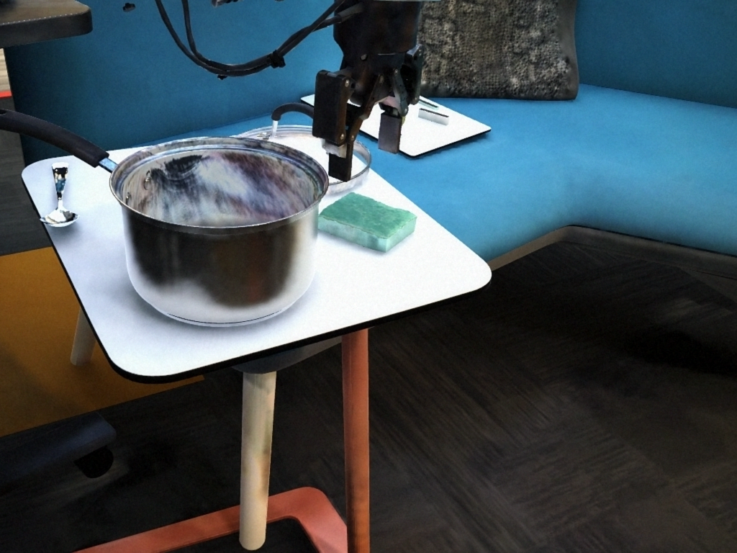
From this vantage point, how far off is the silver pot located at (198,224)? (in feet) 2.7 ft
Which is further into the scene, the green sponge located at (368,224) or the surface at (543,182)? The surface at (543,182)
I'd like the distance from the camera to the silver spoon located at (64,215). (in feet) 2.8 ft
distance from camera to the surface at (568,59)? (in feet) 5.6 ft
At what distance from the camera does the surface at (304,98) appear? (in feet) 5.3 ft
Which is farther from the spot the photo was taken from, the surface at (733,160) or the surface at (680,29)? The surface at (680,29)
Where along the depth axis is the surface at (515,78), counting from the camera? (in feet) 5.6 ft
